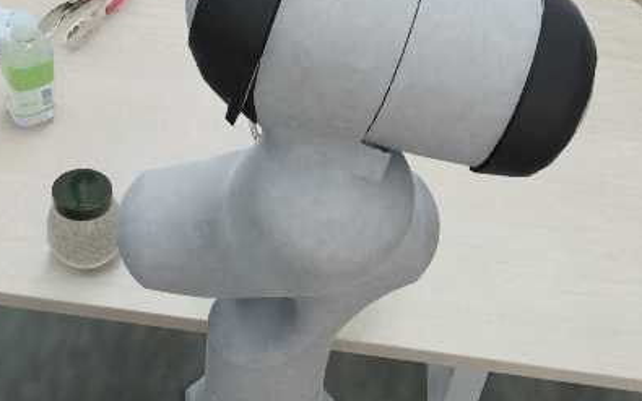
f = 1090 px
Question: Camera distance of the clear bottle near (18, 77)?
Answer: 134.6 cm

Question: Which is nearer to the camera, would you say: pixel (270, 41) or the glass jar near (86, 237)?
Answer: pixel (270, 41)

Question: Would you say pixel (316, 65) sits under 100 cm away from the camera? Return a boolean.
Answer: true

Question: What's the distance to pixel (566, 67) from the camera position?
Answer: 53.6 cm

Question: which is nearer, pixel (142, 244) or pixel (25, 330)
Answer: pixel (142, 244)

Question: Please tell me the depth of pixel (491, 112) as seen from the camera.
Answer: 53.7 cm

